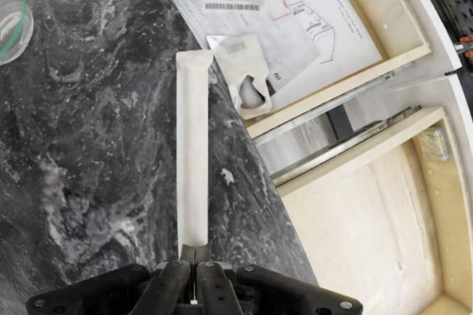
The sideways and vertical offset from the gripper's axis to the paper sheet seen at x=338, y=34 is 18 cm right and 23 cm up.
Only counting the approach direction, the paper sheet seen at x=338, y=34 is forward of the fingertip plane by 17 cm.
